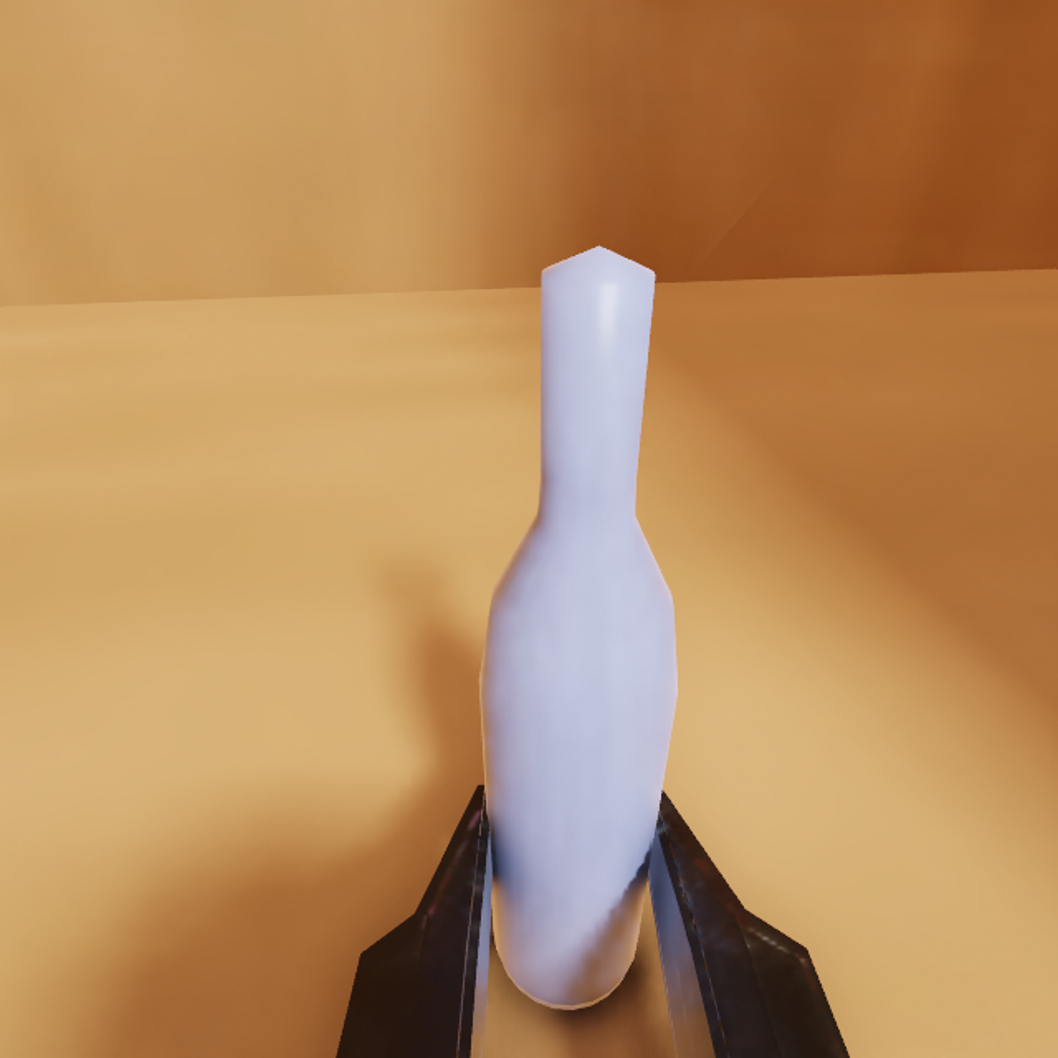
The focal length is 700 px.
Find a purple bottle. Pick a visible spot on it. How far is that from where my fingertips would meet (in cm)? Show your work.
Where the fingertips would meet: pixel (567, 790), depth ≈ 11.0 cm
Purple bottle: pixel (579, 736), depth ≈ 7.4 cm
Forward = object depth - fingertip depth = 7.4 - 11.0 = -3.6 cm
Right of the fingertips ≈ -0.1 cm
Down from the fingertips ≈ -1.9 cm
Distance = sqrt(forward^2 + right^2 + down^2) = sqrt((-3.6)^2 + (-0.1)^2 + (-1.9)^2) = 4.1 cm
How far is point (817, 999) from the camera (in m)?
0.070
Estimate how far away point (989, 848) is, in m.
0.132
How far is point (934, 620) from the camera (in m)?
0.184
